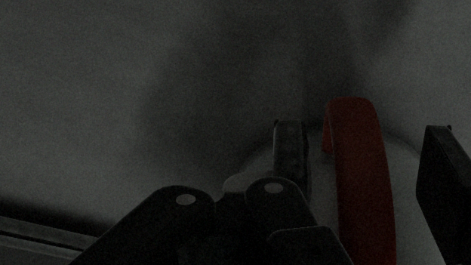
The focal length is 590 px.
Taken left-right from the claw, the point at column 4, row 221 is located fourteen centimetres to the left.
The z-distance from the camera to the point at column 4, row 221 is twenty-five centimetres.
